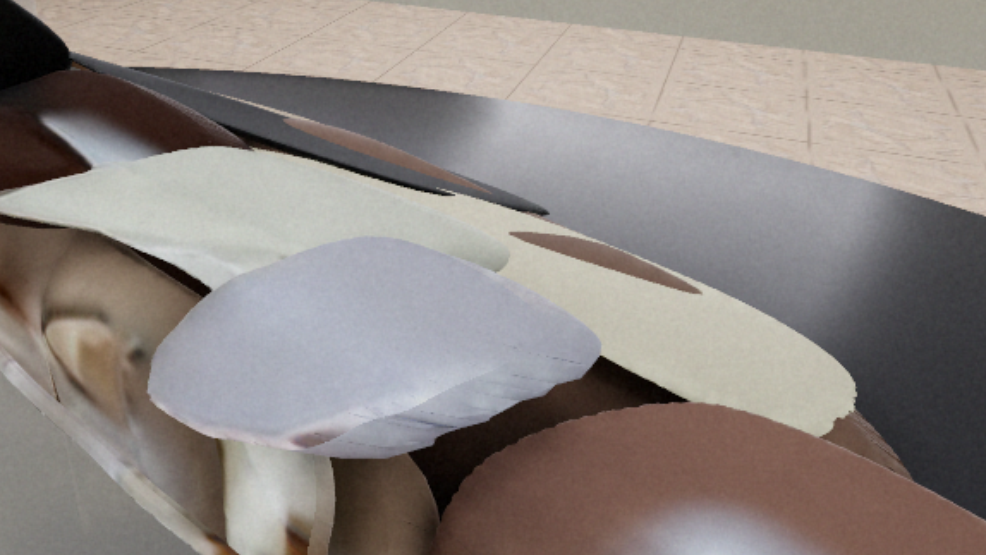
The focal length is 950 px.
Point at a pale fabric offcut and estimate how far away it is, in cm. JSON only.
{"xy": [332, 382], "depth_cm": 11.4}
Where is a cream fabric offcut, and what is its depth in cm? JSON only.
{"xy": [270, 222], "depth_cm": 15.8}
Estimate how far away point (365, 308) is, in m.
0.13
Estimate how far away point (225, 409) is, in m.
0.11
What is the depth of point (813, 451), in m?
0.14
